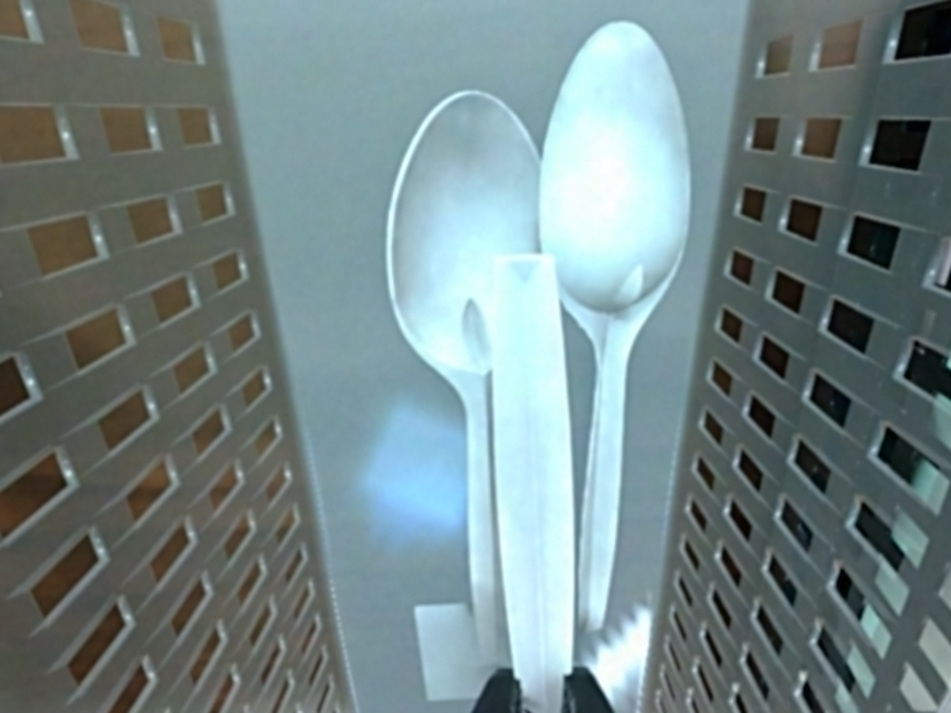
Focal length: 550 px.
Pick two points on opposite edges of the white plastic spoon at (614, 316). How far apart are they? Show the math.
True size ≈ 13.4 cm
Edges: (614, 21), (614, 552)
Size in the image = 552 − 21 = 531 px
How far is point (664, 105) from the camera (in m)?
0.111
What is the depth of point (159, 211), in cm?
12.5
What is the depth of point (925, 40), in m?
0.102
